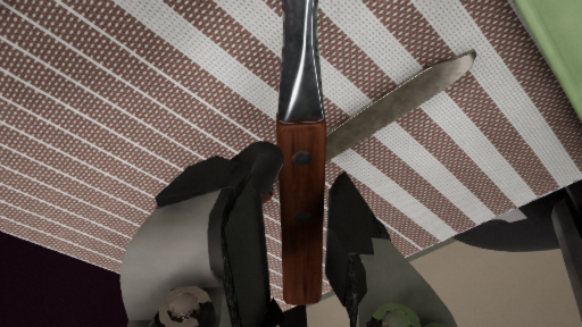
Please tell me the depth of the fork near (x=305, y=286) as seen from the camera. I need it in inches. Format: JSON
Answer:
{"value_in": 6.5}
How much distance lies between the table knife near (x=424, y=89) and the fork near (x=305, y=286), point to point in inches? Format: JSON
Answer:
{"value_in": 3.5}
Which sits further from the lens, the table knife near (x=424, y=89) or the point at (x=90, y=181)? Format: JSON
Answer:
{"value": "point at (x=90, y=181)"}
